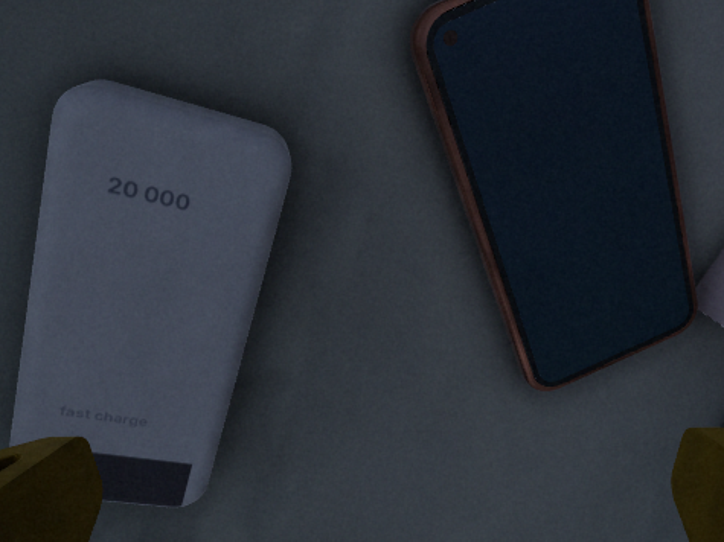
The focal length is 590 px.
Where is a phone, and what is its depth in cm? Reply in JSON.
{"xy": [583, 169], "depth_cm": 21.5}
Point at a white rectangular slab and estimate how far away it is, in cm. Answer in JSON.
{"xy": [115, 188], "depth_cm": 17.0}
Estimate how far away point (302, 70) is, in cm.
19.4
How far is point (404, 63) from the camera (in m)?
0.199
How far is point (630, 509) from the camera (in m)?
0.308
